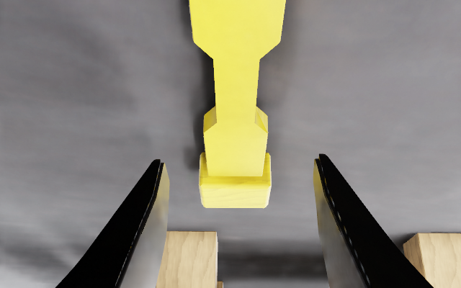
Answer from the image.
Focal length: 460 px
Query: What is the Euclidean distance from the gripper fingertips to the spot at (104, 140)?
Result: 0.052 metres
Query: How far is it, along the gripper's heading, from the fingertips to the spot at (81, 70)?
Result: 0.014 metres
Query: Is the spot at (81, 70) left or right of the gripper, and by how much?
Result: left: 0.039 metres
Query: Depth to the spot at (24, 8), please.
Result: 0.097 metres
